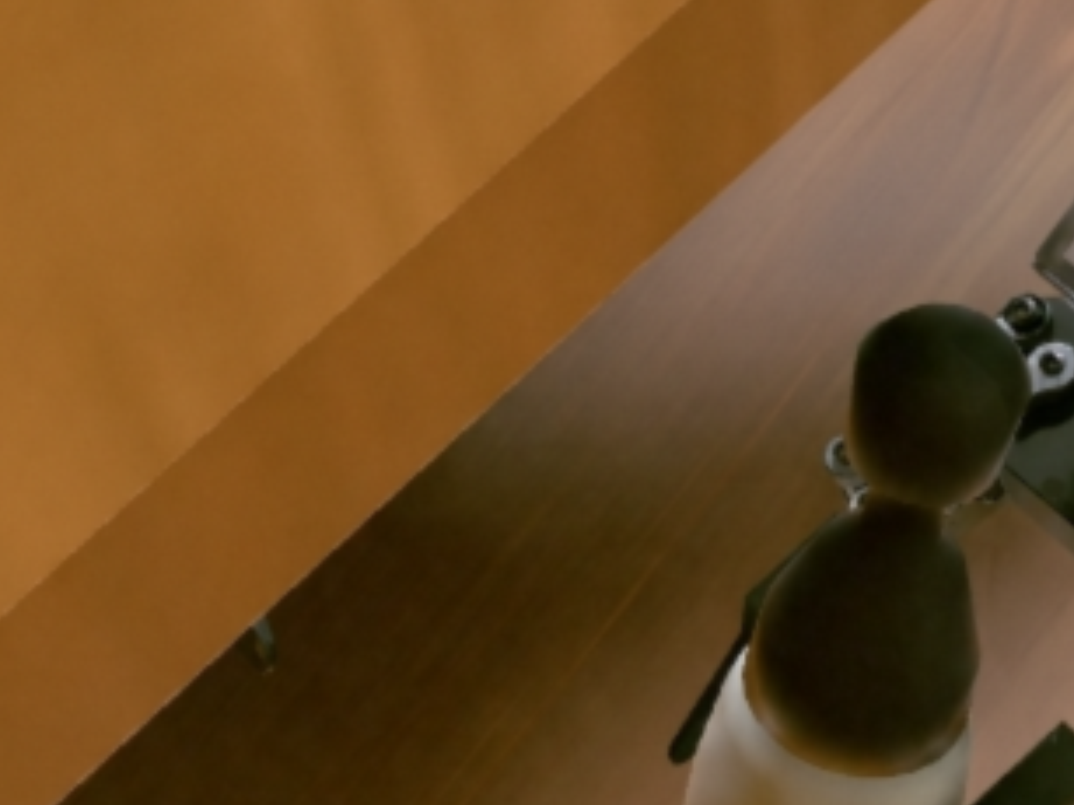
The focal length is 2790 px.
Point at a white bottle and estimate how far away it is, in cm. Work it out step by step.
Location: (886, 642)
Endpoints: (720, 688), (972, 757)
Apparent span = √((972 - 720)² + (757 - 688)²) = 261 px
Actual span ≈ 5.0 cm
Distance from the camera = focal length · actual span / apparent span = 2790 · 5.0 / 261 = 53.4 cm
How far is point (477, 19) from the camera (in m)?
0.370
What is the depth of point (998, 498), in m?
0.588
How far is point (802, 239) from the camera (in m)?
1.063
